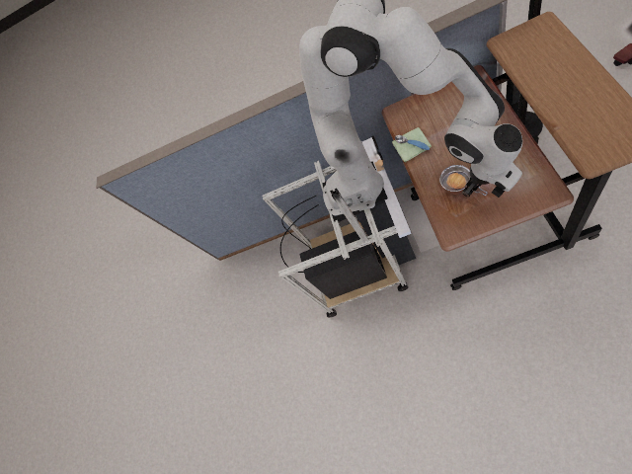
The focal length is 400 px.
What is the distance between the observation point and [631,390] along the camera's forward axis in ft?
4.66

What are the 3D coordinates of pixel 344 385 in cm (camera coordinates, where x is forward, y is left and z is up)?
(180.5, -12.8, -66.8)

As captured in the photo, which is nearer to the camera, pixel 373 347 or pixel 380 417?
pixel 380 417

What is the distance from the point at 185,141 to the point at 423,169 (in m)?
0.89

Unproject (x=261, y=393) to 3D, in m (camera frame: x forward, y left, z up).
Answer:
(1.934, 0.260, -0.747)

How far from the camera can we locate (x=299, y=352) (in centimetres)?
194.5

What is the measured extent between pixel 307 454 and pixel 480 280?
1073 millimetres

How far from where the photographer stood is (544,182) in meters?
1.21

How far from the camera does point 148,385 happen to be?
7.155 ft

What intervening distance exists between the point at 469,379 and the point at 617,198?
1.01 m

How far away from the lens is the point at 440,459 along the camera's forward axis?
1557 mm

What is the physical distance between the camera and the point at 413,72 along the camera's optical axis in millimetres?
831

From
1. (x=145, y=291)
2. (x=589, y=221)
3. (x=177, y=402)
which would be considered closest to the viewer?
(x=589, y=221)

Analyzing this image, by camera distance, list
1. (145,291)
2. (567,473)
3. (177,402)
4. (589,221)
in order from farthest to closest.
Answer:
(145,291) → (177,402) → (589,221) → (567,473)

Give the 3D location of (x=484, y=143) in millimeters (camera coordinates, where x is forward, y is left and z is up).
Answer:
(946, -403, 223)

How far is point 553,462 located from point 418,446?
48.4cm

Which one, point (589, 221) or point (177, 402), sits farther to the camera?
point (177, 402)

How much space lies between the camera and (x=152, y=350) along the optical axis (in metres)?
2.26

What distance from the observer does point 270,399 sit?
1906mm

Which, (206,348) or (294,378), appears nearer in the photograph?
(294,378)

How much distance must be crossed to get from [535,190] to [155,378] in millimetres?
2022

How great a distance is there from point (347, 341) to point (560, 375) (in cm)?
87.9

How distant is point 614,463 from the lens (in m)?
1.36
